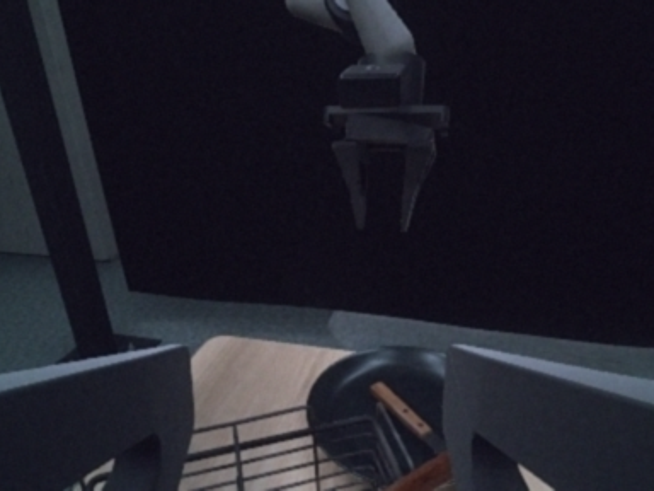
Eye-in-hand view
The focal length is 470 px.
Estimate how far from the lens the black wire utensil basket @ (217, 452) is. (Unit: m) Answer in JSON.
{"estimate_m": 0.3}
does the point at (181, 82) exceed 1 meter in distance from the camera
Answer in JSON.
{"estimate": true}
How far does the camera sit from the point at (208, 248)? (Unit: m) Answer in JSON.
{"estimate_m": 1.6}
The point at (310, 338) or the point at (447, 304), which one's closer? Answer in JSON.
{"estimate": "point at (447, 304)"}
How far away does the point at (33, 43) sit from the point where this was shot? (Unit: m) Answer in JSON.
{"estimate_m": 1.3}
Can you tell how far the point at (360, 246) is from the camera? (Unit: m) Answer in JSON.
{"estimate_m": 1.5}
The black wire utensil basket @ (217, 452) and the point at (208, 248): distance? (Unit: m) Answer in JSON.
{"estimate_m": 1.3}
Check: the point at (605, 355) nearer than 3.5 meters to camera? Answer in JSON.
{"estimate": true}
